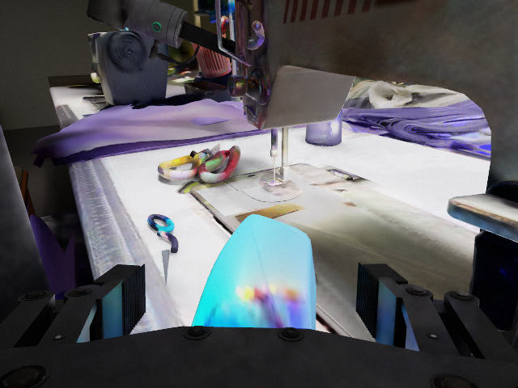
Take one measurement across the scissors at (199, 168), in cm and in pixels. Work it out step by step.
Physical span ≈ 9.9 cm
Edge pixels: (165, 178), (240, 157)
Span in the image = √((240 − 165)² + (178 − 157)²) = 78 px
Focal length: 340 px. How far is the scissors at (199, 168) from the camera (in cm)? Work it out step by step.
Distance = focal length × physical span ÷ span in the image = 340 × 9.9 ÷ 78 = 43.2 cm
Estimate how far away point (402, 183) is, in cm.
41.1
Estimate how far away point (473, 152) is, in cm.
54.0
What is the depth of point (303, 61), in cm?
24.3
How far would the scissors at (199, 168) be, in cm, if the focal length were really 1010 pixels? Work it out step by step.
Distance = focal length × physical span ÷ span in the image = 1010 × 9.9 ÷ 78 = 128.2 cm
